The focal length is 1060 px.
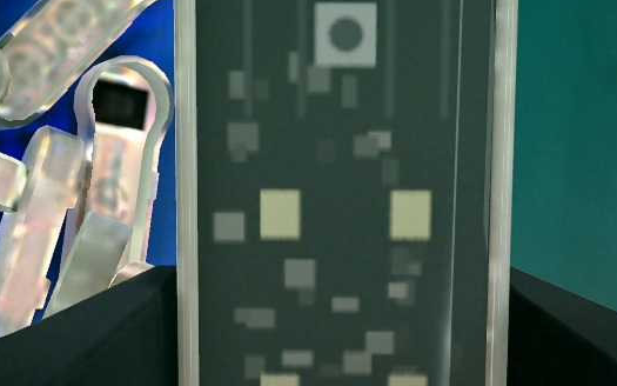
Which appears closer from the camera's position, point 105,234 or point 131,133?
point 105,234

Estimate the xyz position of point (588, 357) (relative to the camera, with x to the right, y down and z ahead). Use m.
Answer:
(0.018, 0.011, 0.069)

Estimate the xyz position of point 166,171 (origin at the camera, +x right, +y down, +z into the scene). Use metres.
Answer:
(-0.029, -0.004, 0.215)

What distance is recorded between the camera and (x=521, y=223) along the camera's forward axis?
0.268 meters

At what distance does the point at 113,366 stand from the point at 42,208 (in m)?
0.124

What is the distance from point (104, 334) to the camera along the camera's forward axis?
7.2 cm

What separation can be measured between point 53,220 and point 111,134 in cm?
2.7

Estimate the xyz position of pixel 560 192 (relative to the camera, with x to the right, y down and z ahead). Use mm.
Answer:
(65, 0, 275)

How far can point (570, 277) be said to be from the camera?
0.275 meters

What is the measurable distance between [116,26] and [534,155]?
0.378 ft

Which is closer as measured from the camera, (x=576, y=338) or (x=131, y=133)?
(x=576, y=338)

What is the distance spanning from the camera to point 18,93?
0.668ft

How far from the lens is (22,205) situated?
191mm

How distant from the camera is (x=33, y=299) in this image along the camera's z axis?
18.9cm

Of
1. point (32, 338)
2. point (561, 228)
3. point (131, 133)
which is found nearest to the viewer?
point (32, 338)

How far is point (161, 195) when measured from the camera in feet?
0.705

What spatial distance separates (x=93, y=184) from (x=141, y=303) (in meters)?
0.131

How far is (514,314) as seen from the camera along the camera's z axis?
0.088m

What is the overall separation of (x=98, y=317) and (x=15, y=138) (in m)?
0.135

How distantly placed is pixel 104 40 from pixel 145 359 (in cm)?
13.5

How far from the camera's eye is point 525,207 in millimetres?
269

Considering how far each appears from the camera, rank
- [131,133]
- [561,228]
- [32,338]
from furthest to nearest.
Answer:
[561,228], [131,133], [32,338]
